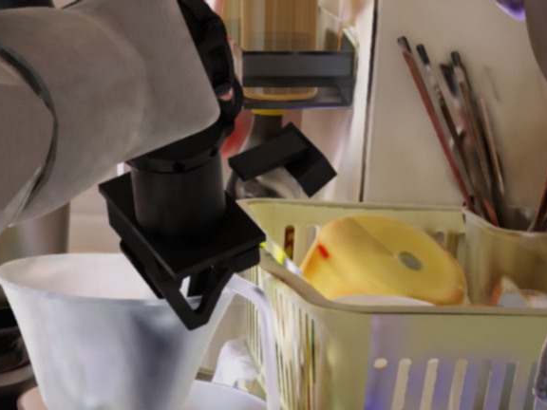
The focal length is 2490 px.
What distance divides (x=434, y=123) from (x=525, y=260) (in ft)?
0.52

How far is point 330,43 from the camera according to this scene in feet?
7.81

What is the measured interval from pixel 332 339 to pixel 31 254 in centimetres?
44.4

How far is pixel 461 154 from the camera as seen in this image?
218.1 centimetres

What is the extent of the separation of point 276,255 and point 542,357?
1.659 feet

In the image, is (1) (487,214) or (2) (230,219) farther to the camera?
(1) (487,214)

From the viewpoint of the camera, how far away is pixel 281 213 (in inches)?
86.17

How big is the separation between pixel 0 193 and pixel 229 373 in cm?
107.9

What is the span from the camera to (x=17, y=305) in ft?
5.41

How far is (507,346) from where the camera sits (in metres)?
1.80

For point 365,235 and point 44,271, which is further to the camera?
point 365,235

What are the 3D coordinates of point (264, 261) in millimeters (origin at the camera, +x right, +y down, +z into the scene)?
(-7, 44, 1933)

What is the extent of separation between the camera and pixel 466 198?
218.1 cm

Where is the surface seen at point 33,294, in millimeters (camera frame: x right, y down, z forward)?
(-156, 59, 1621)

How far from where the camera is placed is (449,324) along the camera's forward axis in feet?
5.86

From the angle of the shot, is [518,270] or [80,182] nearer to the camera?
[80,182]

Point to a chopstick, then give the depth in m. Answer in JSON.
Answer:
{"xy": [428, 102], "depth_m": 2.163}

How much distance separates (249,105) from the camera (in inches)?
88.64
